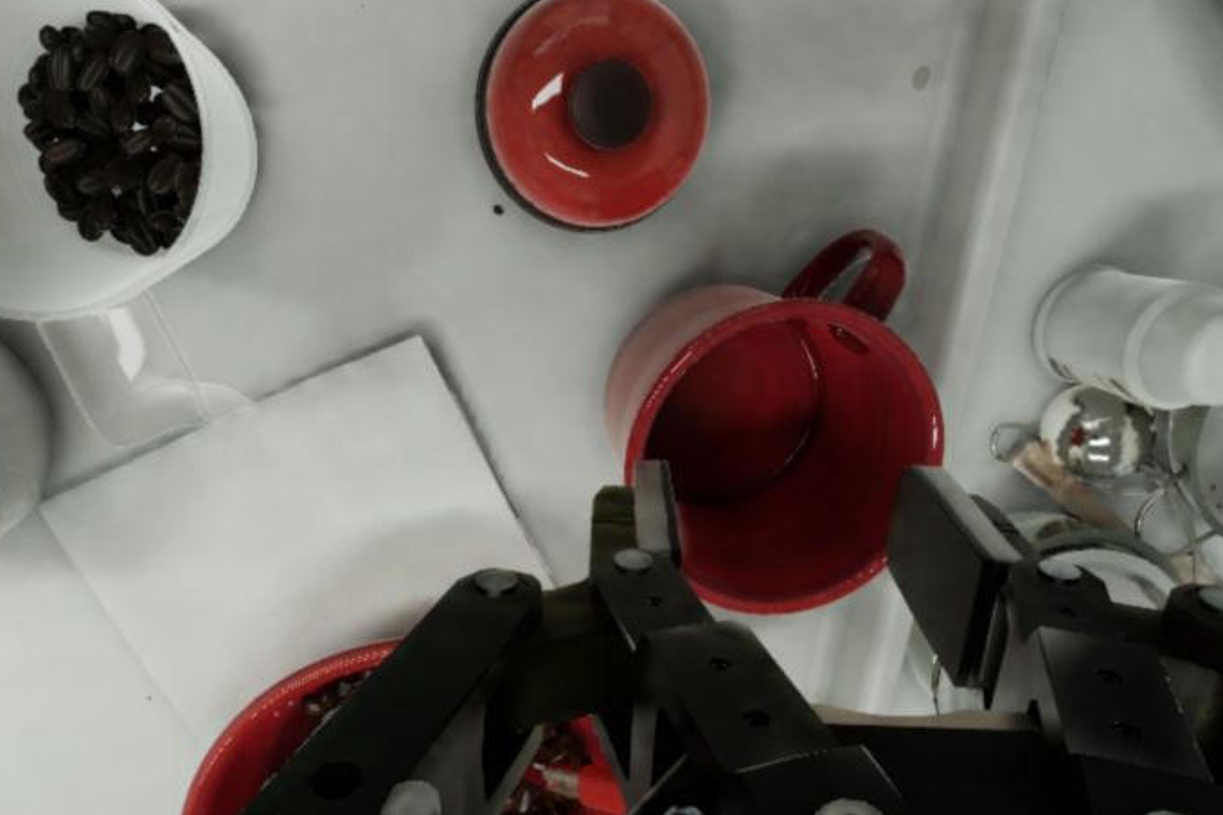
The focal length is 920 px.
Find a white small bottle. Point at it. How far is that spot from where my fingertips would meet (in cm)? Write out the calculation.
Where the fingertips would meet: pixel (776, 510), depth ~ 17.2 cm
White small bottle: pixel (1128, 355), depth ~ 29.0 cm
Ahead = object depth - fingertip depth = 29.0 - 17.2 = 11.8 cm
Right of the fingertips ~ 13.5 cm
Down from the fingertips ~ -4.8 cm
Distance = sqrt(ahead**2 + right**2 + down**2) = sqrt(11.8**2 + 13.5**2 + (-4.8)**2) = 18.6 cm
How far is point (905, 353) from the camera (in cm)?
24.4
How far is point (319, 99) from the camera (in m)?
0.280
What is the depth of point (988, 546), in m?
0.135
